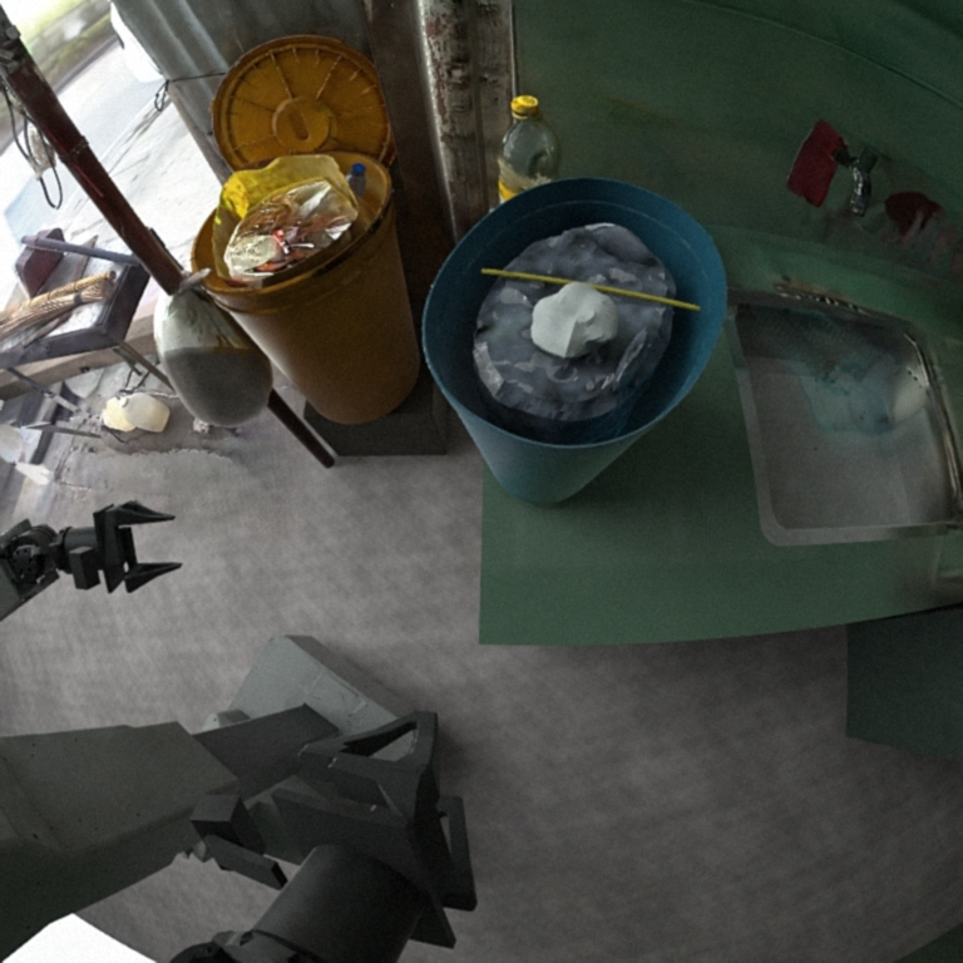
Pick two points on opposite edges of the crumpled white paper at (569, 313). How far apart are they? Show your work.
True size ≈ 5.0 cm
Edge pixels: (558, 293), (590, 352)
Apparent size = √((590 - 558)² + (352 - 293)²) = 67 px
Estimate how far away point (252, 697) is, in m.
1.175
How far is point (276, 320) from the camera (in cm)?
81.5
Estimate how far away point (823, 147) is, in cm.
43.8
